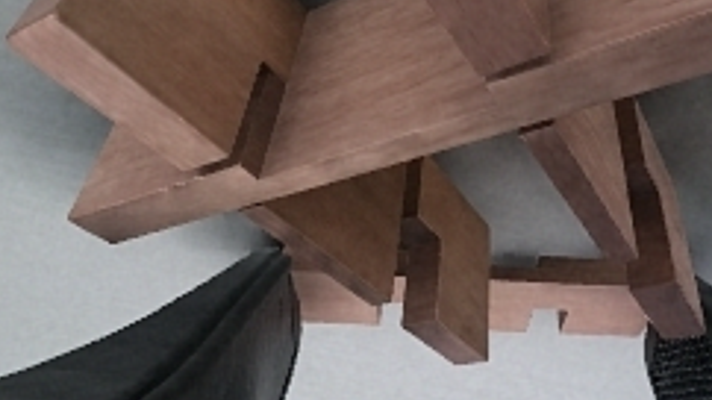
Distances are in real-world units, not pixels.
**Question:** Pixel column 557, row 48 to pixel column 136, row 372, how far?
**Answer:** Approximately 0.062 m

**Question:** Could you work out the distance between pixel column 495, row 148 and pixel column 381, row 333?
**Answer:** Approximately 0.081 m

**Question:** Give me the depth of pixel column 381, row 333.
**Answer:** Approximately 0.157 m

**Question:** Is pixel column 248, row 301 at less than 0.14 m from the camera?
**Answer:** Yes

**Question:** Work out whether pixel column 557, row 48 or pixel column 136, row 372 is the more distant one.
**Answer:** Pixel column 136, row 372

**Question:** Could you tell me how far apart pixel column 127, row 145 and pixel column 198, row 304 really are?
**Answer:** Approximately 0.034 m

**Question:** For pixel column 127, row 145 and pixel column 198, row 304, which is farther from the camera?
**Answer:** Pixel column 198, row 304

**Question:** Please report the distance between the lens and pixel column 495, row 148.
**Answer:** Approximately 0.089 m

